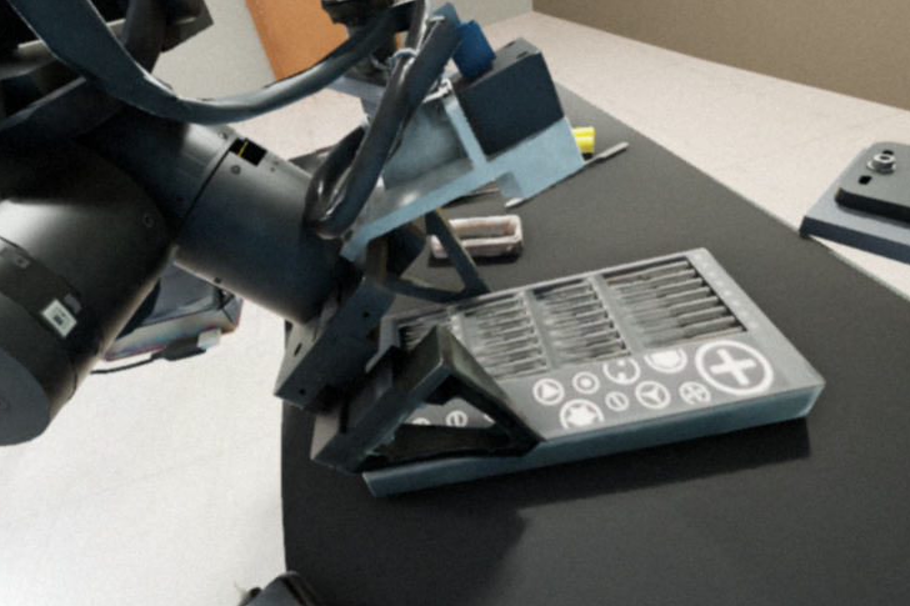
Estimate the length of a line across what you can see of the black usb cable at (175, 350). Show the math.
Real span ≈ 8.7 cm
Endpoints: (102, 373), (220, 337)
Apparent span = √((220 − 102)² + (373 − 337)²) = 123 px
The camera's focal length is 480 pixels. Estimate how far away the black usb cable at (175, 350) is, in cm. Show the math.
Depth = focal length × real span / apparent span = 480 × 8.7 / 123 = 34.0 cm
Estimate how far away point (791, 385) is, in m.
0.195
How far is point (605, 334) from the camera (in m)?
0.234
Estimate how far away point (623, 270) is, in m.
0.262
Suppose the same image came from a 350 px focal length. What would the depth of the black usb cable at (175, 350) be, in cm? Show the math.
Depth = focal length × real span / apparent span = 350 × 8.7 / 123 = 24.8 cm
